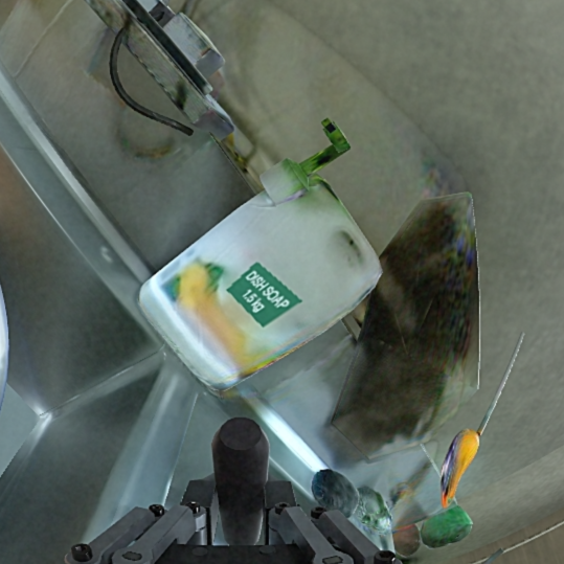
Q: How far must the jaws travel forward to reach the level of the orange teardrop seen at [458, 461]? A rough figure will do. Spell it out.
A: seventeen centimetres
Q: how far should the hand go to the side and up or down to be in front of the power strip seen at [186, 92]
A rough figure will do. Spell it out.
A: left six centimetres; up thirty centimetres
Q: left/right + up/down from the gripper's centerline to the black cord seen at [113, 69]
A rough figure will do. Spell it out.
A: left thirteen centimetres; up thirty-one centimetres
